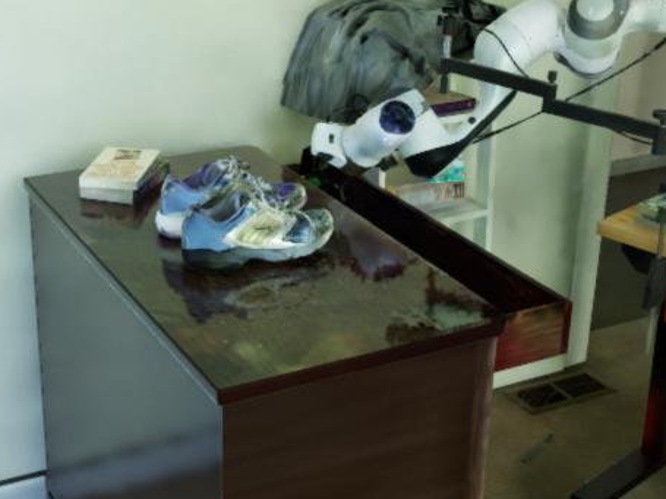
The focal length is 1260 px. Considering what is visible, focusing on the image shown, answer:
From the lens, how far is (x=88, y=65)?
244.7 centimetres

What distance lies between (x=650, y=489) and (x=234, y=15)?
1416 millimetres

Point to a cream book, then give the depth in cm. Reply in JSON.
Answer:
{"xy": [109, 170], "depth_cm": 230.9}

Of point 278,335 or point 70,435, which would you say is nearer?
point 278,335

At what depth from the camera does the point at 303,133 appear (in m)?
2.744

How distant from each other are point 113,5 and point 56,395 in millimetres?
772

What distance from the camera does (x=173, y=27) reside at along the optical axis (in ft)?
8.221

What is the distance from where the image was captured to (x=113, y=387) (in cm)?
214.1

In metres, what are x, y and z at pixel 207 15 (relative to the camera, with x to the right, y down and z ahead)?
(-0.253, -0.471, 2.532)

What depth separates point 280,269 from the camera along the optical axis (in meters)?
2.032

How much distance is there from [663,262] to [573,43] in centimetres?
44.7

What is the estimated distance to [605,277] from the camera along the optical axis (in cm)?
397.0

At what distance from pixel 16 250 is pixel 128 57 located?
444 millimetres

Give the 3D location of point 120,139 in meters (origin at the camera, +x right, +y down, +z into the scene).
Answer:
(-0.428, -0.221, 2.536)

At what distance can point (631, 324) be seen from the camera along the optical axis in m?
3.666

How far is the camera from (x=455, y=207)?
2815mm

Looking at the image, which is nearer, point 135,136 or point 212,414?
point 212,414

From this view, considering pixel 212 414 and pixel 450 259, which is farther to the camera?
pixel 450 259
